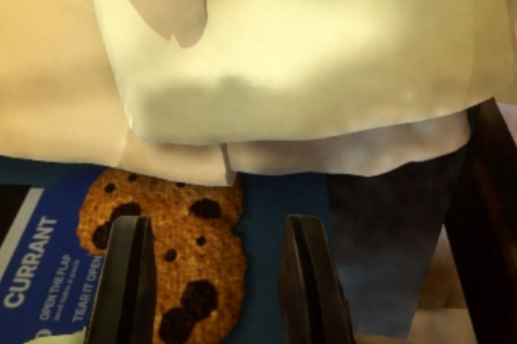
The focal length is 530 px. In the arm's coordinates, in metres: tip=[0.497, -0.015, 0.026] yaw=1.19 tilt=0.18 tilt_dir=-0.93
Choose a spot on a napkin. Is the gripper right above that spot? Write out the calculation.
Napkin: pixel (416, 39)
Where the gripper would land: (240, 38)
Gap right in the image ≈ 0.050 m
Gap up in the image ≈ 0.008 m
Image right, in the arm's axes = (cos(yaw), sin(yaw)) = (cos(1.19), sin(1.19)) = (0.372, 0.928)
Image up, in the arm's axes = (-sin(yaw), cos(yaw)) = (-0.928, 0.372)
Move = gap right × image right + gap up × image up = 0.050 × (0.372, 0.928) + 0.008 × (-0.928, 0.372) = (0.011, 0.049) m
Target = tip + move = (0.497, -0.015) + (0.011, 0.049) = (0.508, 0.034) m
Distance to move = √(0.011² + 0.049²) = 0.050 m
Lined up (within 0.02 m)? 0.050 ≥ 0.02, so no
